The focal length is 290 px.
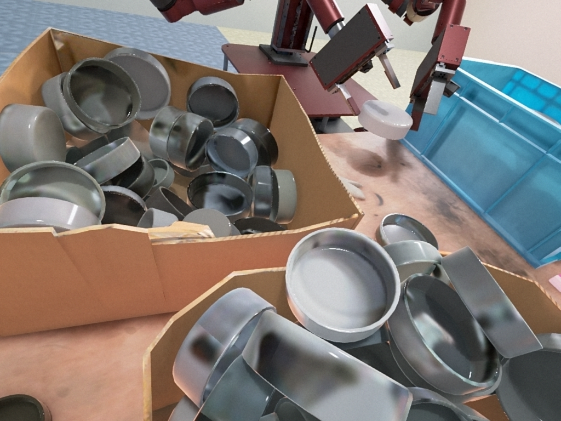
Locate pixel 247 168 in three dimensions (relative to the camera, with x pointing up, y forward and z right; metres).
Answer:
(0.085, 0.577, -0.066)

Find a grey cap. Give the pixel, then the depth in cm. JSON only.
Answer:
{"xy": [333, 374], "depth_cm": 15.0}

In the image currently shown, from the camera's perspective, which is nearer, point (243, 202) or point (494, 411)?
point (494, 411)

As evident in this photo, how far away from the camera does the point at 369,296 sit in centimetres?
26.6

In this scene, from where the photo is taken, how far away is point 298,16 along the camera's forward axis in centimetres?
113.5

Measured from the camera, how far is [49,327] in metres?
0.34

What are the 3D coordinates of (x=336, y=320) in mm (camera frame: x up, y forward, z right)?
(-97, 252, 50)

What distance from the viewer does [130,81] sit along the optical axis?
46.1 centimetres

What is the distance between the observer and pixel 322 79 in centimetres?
63.8

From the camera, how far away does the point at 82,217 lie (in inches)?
12.19

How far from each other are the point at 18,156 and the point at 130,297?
20.5cm

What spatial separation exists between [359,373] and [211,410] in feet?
0.28

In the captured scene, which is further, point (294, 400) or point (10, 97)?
point (10, 97)

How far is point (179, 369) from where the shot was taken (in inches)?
7.87

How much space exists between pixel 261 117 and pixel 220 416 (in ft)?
1.83

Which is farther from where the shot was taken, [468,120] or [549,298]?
[468,120]

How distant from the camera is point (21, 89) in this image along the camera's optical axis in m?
0.36

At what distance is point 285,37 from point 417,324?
1262 mm
